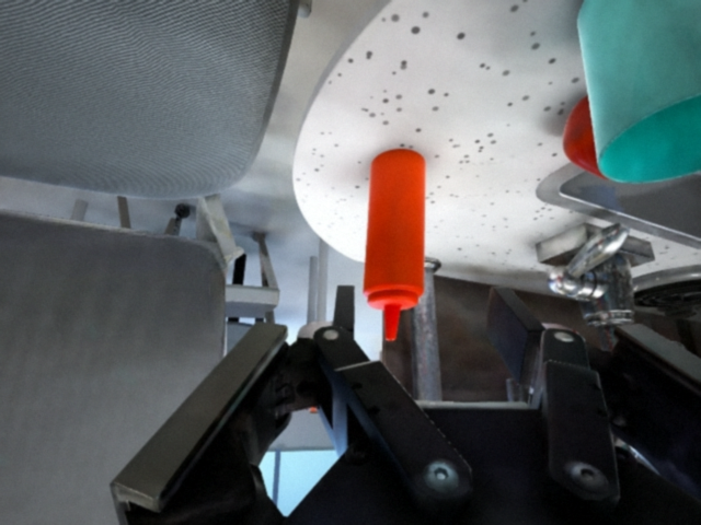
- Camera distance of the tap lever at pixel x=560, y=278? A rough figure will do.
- Its depth is about 32 cm.
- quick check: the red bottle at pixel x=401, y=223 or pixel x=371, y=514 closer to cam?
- Closer: pixel x=371, y=514
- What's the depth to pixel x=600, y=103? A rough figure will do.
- Estimated at 13 cm.
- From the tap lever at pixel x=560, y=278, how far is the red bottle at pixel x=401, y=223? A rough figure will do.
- It's about 18 cm.
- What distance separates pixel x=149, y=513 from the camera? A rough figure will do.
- It's about 7 cm away.
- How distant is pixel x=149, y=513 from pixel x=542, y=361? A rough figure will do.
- Approximately 10 cm.
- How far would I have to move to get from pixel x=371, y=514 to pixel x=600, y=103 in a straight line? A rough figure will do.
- I'd say 14 cm.
